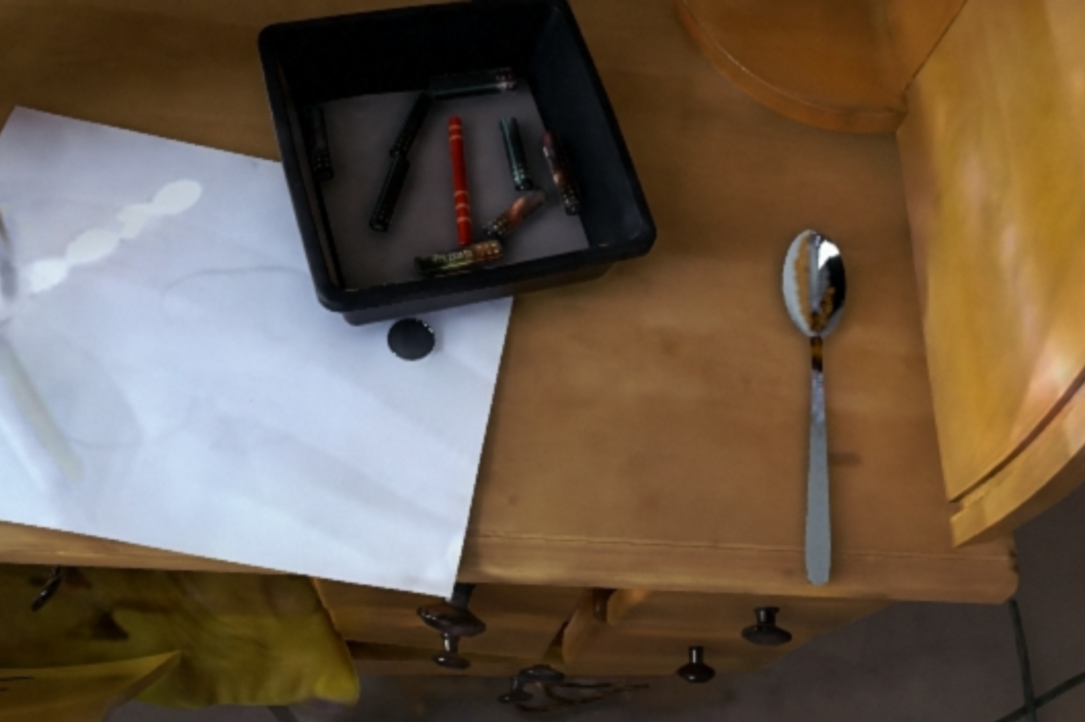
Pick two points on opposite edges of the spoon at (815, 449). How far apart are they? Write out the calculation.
True size ≈ 20.0 cm
Opposite edges: (815, 229), (815, 584)
Apparent size = 584 - 229 = 355 px
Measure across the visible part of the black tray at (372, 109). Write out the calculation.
True size ≈ 17.4 cm
Opposite edges: (285, 181), (614, 115)
Apparent size = √((614 - 285)² + (181 - 115)²) = 336 px
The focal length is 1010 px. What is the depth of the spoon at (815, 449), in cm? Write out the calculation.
Distance = focal length · true size / apparent size = 1010 · 20.0 / 355 = 56.9 cm
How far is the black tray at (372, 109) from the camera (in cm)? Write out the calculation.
Distance = focal length · true size / apparent size = 1010 · 17.4 / 336 = 52.3 cm
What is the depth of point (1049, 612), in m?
1.36
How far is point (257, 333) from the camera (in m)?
0.51
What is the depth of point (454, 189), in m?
0.56
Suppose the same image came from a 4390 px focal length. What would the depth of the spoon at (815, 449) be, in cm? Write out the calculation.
Distance = focal length · true size / apparent size = 4390 · 20.0 / 355 = 247.3 cm
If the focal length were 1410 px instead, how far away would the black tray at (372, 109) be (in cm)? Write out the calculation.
Distance = focal length · true size / apparent size = 1410 · 17.4 / 336 = 73.0 cm
